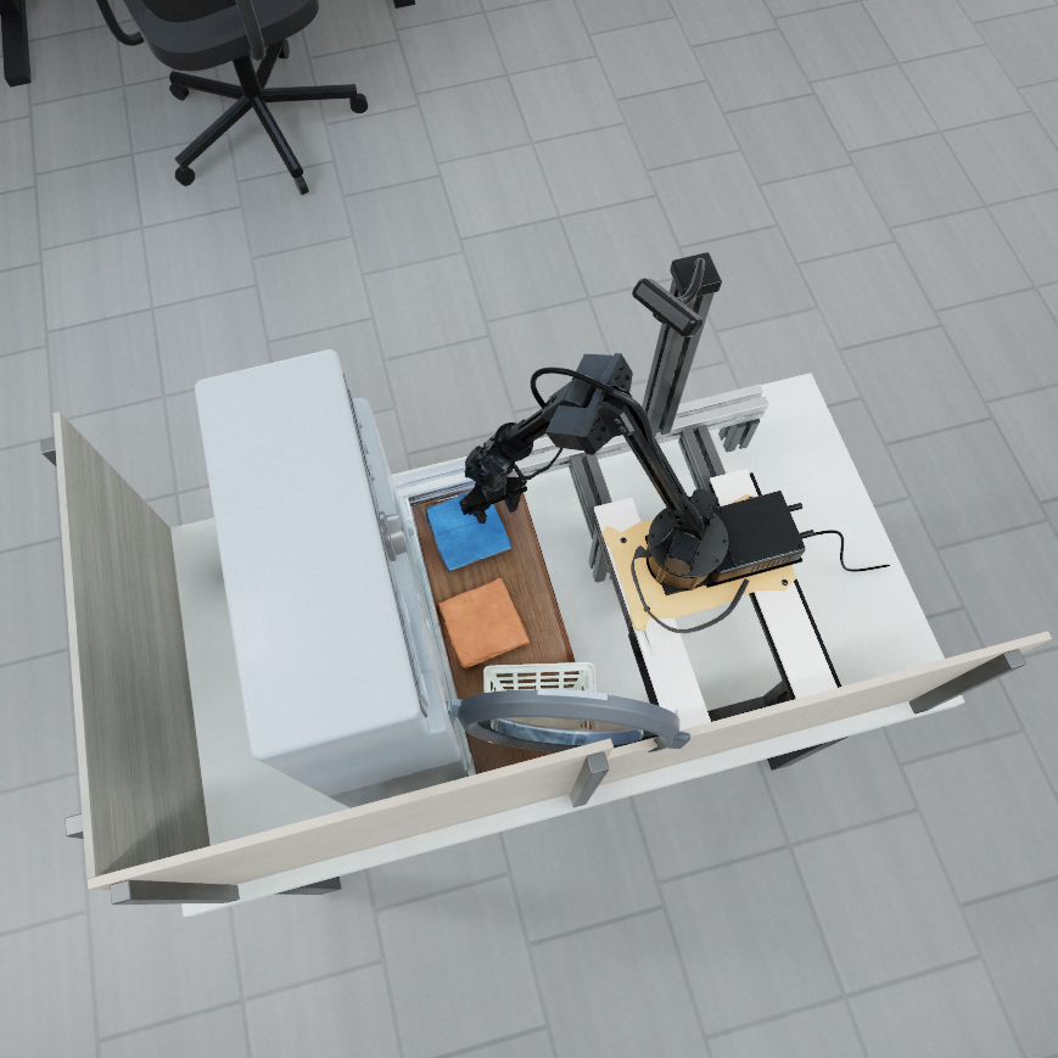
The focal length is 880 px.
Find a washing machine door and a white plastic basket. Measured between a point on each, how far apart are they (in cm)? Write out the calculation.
Washing machine door: at (564, 723), depth ≈ 101.8 cm
White plastic basket: at (488, 675), depth ≈ 117.2 cm
Gap across the image ≈ 9.4 cm
Depth gap = 117.2 - 101.8 = 15.4 cm
Straight-line distance = √(gap across the image² + depth gap²) = √(9.4² + 15.4²) = 18.0 cm
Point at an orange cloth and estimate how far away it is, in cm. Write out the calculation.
Location: (481, 611)
Edge pixels: (469, 590), (496, 656)
Size in pixels = √((496 - 469)² + (656 - 590)²) = 71 px
Actual size ≈ 10.2 cm
Distance = focal length × actual size / size in pixels = 880 × 10.2 / 71 = 126.4 cm
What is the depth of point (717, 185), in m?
2.663
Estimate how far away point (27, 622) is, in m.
2.191
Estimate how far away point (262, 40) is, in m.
2.247
